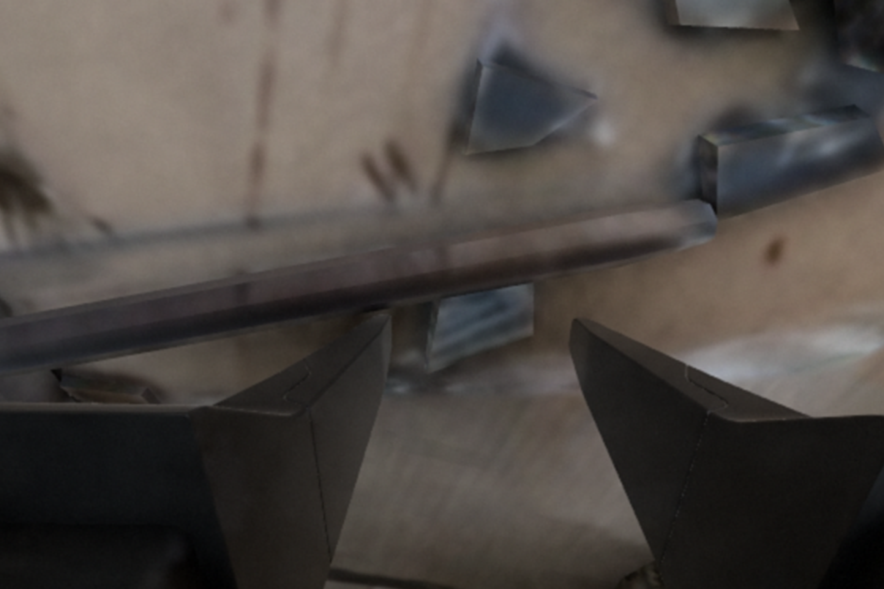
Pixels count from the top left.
Given the wrist camera frame, should the end effector be moved up or down to point directly at the spot at pixel (376, 435)?
Answer:
Down.
distance from fingertips to the spot at pixel (313, 329) in centimeters?
Answer:
Around 5.7 centimeters.
Sideways distance, fingertips to the spot at pixel (376, 435) in centimeters?
Answer:
Left by 3.8 centimeters.
Distance the end effector must still advance to draw level with the spot at pixel (376, 435) in centimeters?
Answer:
Around 1.8 centimeters.
